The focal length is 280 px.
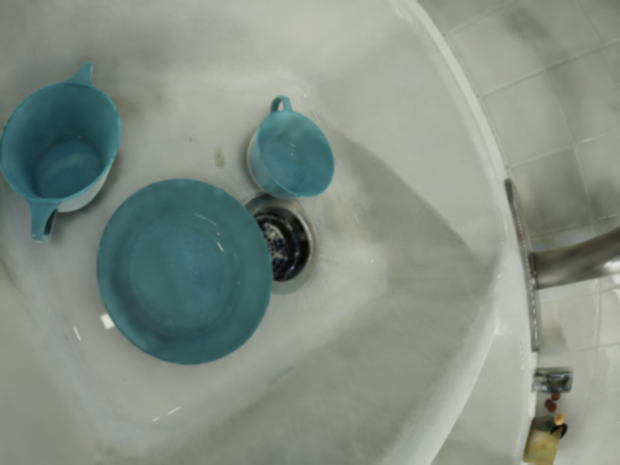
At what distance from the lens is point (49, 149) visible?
15.8 centimetres

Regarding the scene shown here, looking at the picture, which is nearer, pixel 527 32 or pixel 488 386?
pixel 527 32

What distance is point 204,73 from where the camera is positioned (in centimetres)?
26.2

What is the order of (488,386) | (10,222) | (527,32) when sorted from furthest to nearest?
(488,386) > (527,32) > (10,222)

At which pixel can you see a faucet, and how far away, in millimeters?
(599, 255), 182 millimeters

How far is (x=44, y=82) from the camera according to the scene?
5.33 inches

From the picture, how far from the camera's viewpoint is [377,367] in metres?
0.214

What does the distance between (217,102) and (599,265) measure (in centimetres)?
48.7

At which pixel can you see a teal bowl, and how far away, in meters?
[186, 284], 0.226 meters

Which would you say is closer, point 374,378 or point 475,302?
point 374,378

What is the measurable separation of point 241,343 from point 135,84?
271 mm

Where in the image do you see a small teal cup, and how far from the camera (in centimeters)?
(277, 158), 32.0 centimeters

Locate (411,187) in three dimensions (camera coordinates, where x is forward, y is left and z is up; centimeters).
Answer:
(32.6, -12.7, 5.6)

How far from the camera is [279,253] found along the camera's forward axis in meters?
0.356

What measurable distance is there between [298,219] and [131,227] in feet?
0.630

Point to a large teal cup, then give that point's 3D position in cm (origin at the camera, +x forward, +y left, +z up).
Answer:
[46, 147], at (15.5, 23.2, 7.5)

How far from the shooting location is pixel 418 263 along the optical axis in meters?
0.345

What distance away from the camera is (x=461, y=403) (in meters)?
0.162

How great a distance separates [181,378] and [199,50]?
319 millimetres

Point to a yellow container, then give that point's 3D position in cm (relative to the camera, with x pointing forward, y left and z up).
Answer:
[537, 439], at (26.9, -40.7, -37.1)

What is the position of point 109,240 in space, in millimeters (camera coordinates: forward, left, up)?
(166, 147, -6)

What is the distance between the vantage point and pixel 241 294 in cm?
24.9
